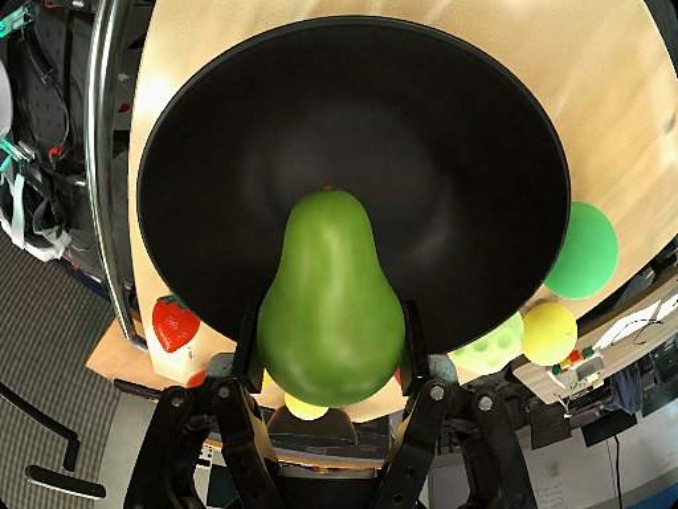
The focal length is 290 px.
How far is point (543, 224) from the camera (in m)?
0.096
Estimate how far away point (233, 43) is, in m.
0.097
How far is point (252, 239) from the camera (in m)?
0.162
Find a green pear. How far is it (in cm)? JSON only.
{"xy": [340, 309], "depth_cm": 9.4}
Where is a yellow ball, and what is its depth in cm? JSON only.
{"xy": [555, 325], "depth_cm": 19.2}
